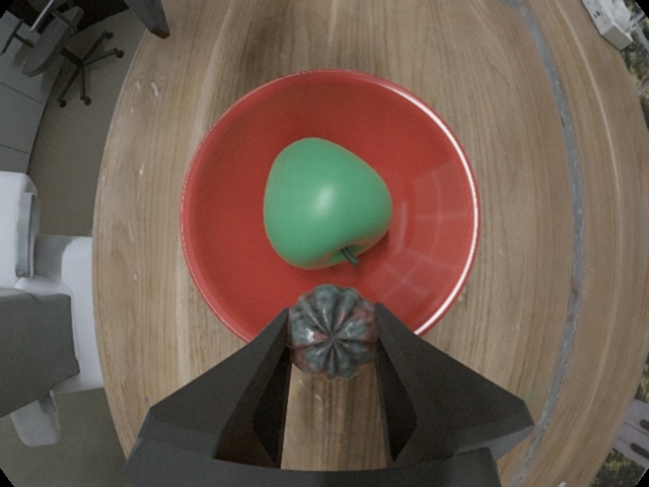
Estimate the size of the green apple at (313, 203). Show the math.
True size ≈ 6.2 cm
Endpoints: (263, 203), (392, 203)
Size in pixels = 392 - 263 = 129 px
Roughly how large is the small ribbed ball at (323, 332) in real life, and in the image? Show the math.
True size ≈ 3.4 cm
Endpoints: (288, 330), (377, 336)
Size in pixels = √((377 - 288)² + (336 - 330)²) = 89 px
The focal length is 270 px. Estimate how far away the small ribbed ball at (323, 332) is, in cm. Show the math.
Depth = focal length × true size / size in pixels = 270 × 3.4 / 89 = 10.3 cm
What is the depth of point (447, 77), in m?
0.19
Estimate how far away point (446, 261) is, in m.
0.14
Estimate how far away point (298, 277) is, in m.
0.17
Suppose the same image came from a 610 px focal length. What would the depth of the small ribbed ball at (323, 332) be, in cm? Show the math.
Depth = focal length × true size / size in pixels = 610 × 3.4 / 89 = 23.3 cm
